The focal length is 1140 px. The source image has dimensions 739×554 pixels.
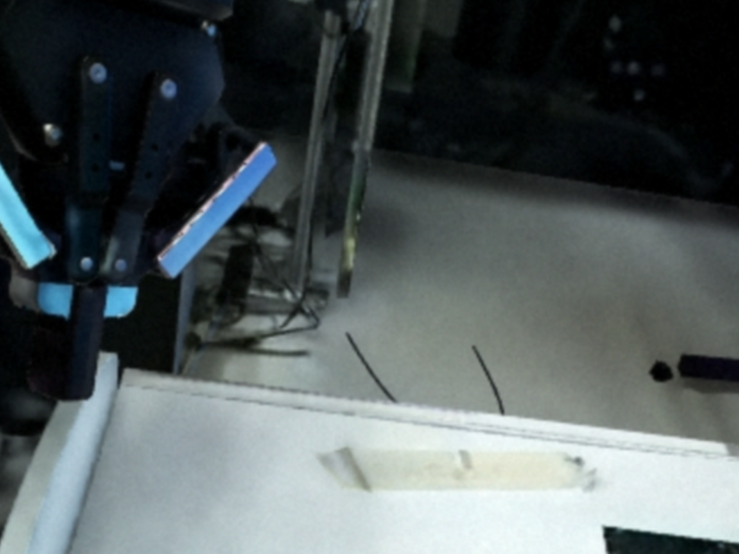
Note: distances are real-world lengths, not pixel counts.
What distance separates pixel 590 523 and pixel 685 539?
0.140 ft

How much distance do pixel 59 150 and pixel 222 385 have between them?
0.19 m

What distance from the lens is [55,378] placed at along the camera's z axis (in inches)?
14.37

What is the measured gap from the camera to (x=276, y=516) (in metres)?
0.46

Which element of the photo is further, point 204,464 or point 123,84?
point 204,464

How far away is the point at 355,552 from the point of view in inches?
17.67

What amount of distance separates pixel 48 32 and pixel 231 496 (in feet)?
0.68

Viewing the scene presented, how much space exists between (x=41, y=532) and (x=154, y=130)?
0.449 ft

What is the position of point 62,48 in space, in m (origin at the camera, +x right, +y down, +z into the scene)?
(-0.090, -0.067, 0.343)

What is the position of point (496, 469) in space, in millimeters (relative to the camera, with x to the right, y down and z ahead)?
(57, 86, 505)

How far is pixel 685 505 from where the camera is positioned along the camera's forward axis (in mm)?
505

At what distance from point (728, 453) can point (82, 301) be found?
1.075ft

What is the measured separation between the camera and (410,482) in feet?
1.60

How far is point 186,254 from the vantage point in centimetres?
38.1

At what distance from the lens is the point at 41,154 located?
34.9 cm

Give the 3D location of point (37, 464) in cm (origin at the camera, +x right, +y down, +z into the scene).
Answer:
(-11.2, 6.3, 38.9)

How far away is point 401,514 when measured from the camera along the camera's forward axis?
47.2cm

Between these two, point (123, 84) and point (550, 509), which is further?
point (550, 509)

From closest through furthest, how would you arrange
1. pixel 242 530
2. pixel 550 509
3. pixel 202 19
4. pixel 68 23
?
pixel 68 23
pixel 202 19
pixel 242 530
pixel 550 509

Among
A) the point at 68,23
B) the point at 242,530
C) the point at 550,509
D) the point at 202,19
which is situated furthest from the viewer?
the point at 550,509

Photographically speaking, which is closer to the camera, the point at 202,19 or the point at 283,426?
the point at 202,19

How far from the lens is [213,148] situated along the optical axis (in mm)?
390
